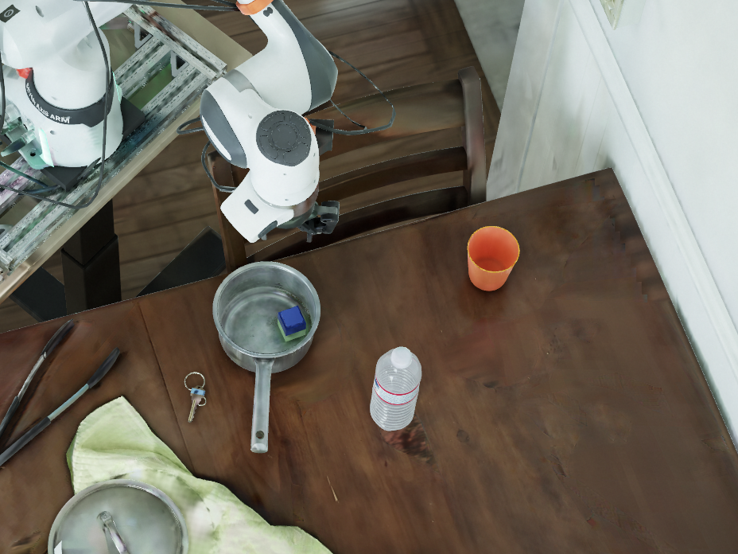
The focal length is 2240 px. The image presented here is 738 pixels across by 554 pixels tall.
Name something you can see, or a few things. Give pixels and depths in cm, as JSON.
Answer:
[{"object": "yellow green towel", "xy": [110, 434], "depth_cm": 318.8}, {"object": "blue block", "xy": [288, 321], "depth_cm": 324.8}, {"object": "orange cup", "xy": [492, 262], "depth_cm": 336.5}, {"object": "steel pot lid", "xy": [148, 528], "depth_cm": 312.0}, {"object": "clear water bottle", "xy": [387, 396], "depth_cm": 312.4}]

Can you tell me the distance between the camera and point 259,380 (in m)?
3.162

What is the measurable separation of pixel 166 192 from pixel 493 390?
3.902ft

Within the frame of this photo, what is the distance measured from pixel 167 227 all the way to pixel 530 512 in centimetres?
128.2

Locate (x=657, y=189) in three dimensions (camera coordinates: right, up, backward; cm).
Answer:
(42.1, 12.7, -326.8)

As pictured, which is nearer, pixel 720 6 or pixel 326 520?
pixel 720 6

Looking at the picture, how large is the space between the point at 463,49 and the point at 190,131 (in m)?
1.579

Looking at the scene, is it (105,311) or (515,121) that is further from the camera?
(515,121)

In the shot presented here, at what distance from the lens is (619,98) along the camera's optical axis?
10.946 ft

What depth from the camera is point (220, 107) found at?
110.08 inches

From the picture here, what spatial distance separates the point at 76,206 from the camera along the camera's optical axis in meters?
3.169

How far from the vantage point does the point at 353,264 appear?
10.994 feet

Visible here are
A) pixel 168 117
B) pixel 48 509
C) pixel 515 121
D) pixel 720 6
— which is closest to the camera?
pixel 720 6

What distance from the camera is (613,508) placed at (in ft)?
10.479

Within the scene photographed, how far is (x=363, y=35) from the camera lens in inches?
175.39

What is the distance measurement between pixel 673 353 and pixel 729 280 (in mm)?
214

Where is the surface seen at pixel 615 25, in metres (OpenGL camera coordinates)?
(0.353, 0.360, -3.201)

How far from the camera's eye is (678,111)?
10.371 feet
